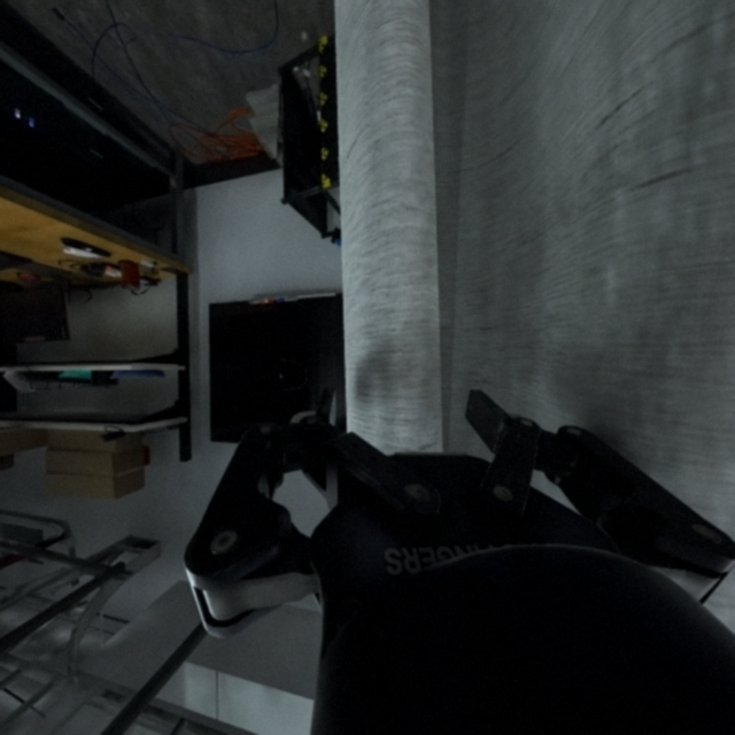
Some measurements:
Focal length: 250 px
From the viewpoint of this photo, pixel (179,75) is 47 inches away.
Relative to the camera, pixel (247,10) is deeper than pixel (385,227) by 33 inches.
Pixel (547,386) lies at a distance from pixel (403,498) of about 5 inches.
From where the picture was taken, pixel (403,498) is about 3 inches away.
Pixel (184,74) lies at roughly 47 inches from the camera.
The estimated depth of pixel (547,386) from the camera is 6 inches.
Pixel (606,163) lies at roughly 5 inches from the camera.
